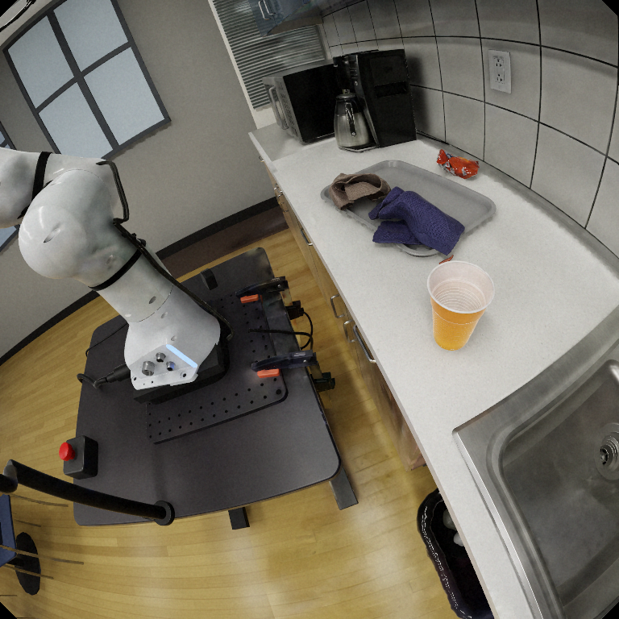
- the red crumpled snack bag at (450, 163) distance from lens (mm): 690
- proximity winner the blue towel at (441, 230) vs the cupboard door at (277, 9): blue towel
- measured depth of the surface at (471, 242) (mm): 542
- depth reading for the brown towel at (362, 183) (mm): 660
